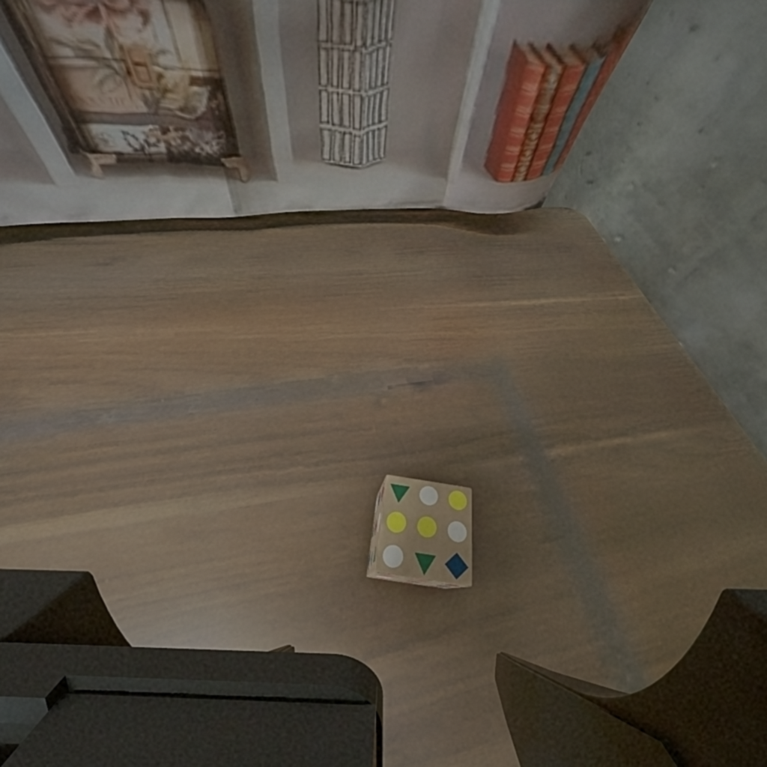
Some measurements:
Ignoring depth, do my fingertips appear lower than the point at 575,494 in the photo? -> Yes
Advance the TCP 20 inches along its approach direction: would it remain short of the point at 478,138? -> No
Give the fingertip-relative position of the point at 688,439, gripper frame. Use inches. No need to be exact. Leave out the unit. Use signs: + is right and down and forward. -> (11, 0, 9)
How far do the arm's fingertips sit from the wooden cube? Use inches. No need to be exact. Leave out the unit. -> 3
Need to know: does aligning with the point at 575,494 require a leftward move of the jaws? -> No
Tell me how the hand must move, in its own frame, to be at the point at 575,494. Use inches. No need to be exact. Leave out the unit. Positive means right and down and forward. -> (6, 1, 7)
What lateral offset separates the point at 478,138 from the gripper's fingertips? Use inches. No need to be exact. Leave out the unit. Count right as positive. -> 3
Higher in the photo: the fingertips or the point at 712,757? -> The fingertips
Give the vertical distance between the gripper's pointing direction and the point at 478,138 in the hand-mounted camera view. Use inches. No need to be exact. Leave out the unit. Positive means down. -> -11
